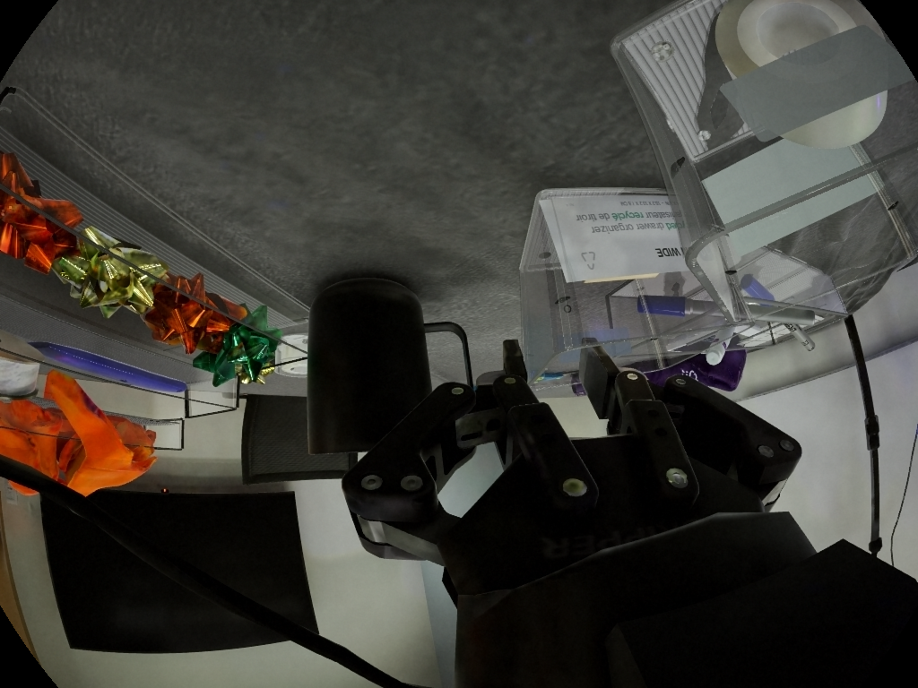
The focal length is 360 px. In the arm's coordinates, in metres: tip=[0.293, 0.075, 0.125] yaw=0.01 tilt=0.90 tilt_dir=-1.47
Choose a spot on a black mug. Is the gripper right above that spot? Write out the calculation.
Black mug: at (357, 316)
Spot straight below the gripper: (535, 280)
Gap right in the image ≈ -0.098 m
Gap up in the image ≈ -0.017 m
Image right, in the arm's axes = (cos(yaw), sin(yaw)) = (cos(0.01), sin(0.01)) = (1.000, 0.010)
Image up, in the arm's axes = (-sin(yaw), cos(yaw)) = (-0.010, 1.000)
Move = gap right × image right + gap up × image up = -0.098 × (1.000, 0.010) + (-0.017) × (-0.010, 1.000) = (-0.098, -0.018) m
Goal = tip + move = (0.293, 0.075) + (-0.098, -0.018) = (0.195, 0.057) m
Length of the move = √((-0.098)² + (-0.018)²) = 0.100 m
Lined up (within 0.02 m)? 0.100 ≥ 0.02, so no
